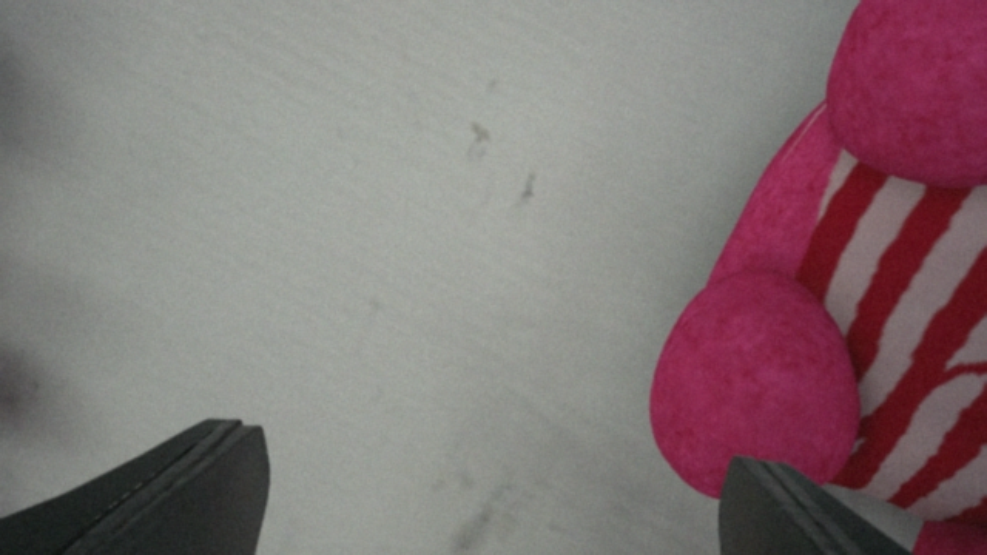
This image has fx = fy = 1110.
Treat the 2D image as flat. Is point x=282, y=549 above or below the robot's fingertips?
In the 2D image, point x=282, y=549 is below the robot's fingertips.
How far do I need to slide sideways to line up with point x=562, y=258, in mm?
10 millimetres to the right, roughly.
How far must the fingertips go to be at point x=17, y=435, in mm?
Close to 180 millimetres.
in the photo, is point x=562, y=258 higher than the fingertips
Yes.
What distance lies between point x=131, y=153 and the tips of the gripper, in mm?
Close to 162 millimetres.
